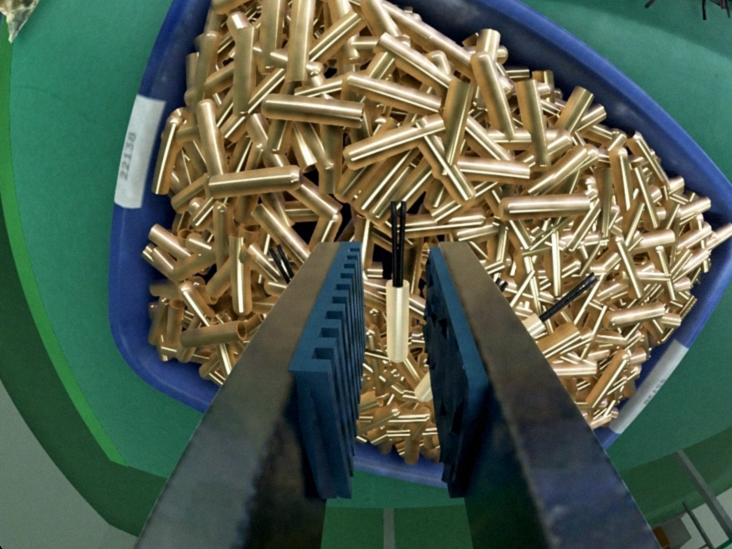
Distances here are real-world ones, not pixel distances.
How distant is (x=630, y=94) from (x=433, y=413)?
0.115 m

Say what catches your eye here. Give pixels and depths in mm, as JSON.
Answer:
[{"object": "cream cylindrical component", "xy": [396, 336], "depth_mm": 89}, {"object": "shiny sleeve", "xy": [610, 320], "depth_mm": 85}]

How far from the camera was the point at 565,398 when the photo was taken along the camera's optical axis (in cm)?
2.6

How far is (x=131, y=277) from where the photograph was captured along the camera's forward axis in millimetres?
105

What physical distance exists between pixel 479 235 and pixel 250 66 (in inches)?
2.79

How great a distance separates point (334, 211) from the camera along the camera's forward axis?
8.5 cm

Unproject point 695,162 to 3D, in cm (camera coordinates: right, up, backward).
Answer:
(10.3, 3.5, -7.0)

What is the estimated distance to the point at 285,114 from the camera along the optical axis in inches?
2.75

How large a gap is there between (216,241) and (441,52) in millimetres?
76

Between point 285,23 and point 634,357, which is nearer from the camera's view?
point 285,23

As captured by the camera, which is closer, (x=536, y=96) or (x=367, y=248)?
(x=536, y=96)

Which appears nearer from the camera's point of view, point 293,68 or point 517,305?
point 293,68

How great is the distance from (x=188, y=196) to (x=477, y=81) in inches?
3.30

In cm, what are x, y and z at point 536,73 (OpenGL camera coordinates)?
(4.3, 5.3, -7.2)

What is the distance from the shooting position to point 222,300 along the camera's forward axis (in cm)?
10.9

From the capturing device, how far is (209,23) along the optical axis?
7.2cm

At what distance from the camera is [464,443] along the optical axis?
0.109ft

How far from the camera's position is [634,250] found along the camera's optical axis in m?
0.081
